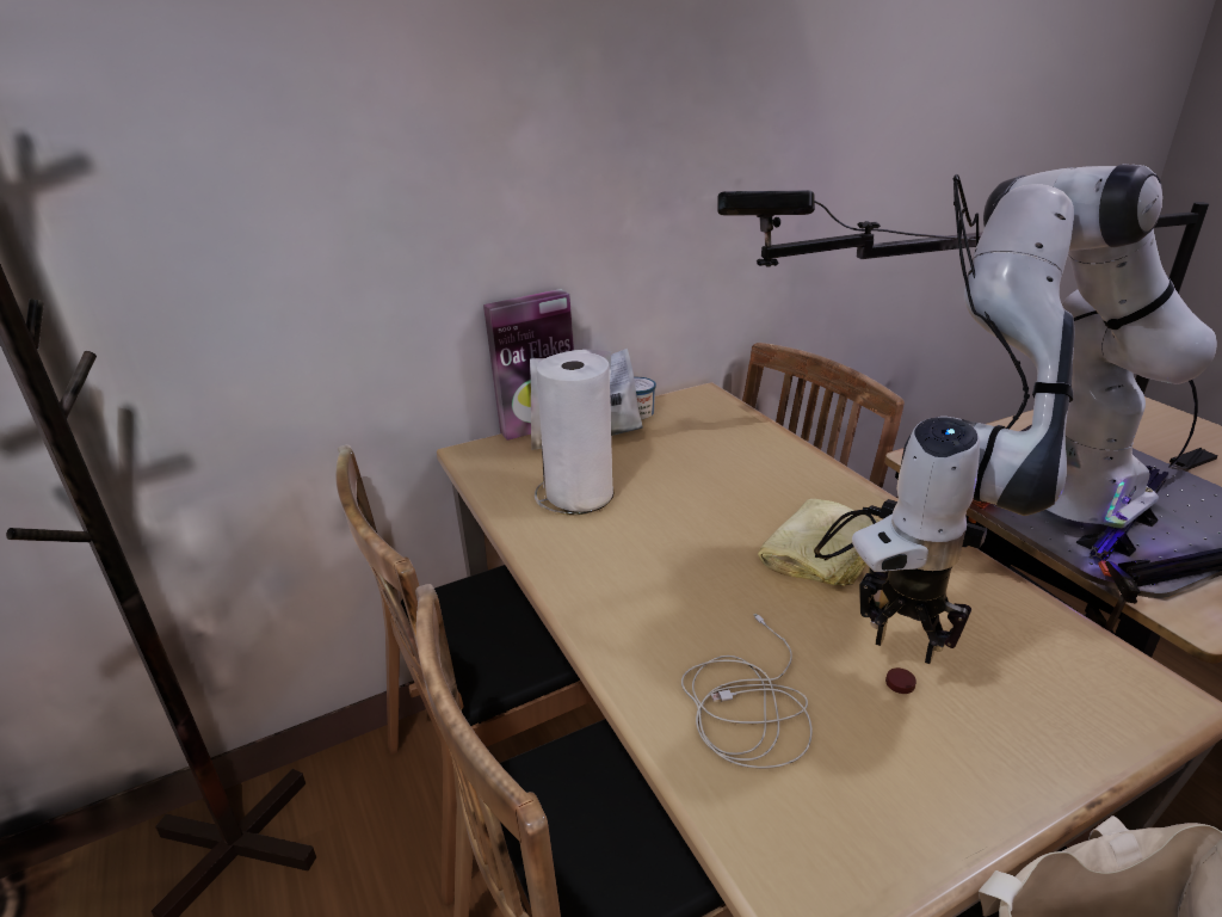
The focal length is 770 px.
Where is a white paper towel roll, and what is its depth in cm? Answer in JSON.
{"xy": [580, 422], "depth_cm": 141.3}
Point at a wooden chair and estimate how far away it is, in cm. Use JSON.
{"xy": [886, 401], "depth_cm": 172.3}
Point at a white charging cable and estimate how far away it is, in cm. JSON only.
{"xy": [718, 695], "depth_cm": 108.9}
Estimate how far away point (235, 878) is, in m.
1.682
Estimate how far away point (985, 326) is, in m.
1.020
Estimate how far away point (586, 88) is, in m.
1.590
